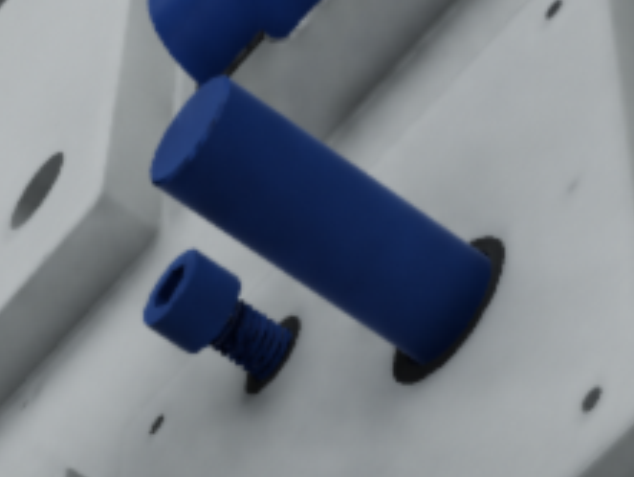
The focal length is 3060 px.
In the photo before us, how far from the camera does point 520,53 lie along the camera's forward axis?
41.7 centimetres

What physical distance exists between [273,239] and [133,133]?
18.4 centimetres

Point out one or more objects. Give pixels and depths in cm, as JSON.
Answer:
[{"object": "blue cylinder peg", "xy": [394, 265], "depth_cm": 37.6}, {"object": "blue bolt", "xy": [205, 314], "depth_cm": 42.0}]

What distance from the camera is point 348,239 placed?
0.374 meters

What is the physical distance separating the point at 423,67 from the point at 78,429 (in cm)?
9.1

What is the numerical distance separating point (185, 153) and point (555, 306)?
48mm

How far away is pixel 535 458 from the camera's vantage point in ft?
1.126

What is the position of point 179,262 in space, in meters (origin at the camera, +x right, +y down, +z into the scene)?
(-0.019, 0.003, 0.427)

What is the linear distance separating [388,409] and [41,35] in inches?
10.38

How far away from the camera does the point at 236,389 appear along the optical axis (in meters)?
0.435

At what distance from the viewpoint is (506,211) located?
390mm

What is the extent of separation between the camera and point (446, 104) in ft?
1.408

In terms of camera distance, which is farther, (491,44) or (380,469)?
(491,44)

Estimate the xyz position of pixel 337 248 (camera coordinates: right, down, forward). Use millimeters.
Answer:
(2, 1, 374)

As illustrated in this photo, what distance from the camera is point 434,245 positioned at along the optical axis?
37.9cm

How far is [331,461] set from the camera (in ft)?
1.285
